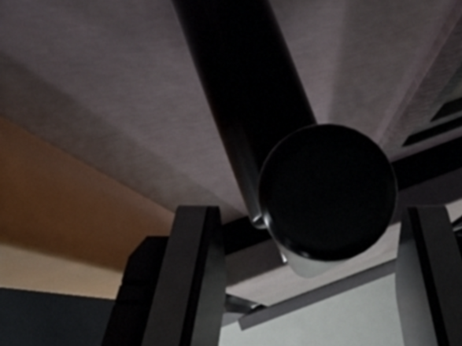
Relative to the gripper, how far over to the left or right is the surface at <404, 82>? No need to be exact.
3 cm right

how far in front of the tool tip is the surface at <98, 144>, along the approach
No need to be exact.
3 cm

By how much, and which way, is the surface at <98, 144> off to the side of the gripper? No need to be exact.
4 cm left

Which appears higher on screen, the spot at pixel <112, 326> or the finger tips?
the finger tips

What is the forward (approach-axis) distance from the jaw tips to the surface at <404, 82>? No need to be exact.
8 cm

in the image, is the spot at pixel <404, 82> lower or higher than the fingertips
higher

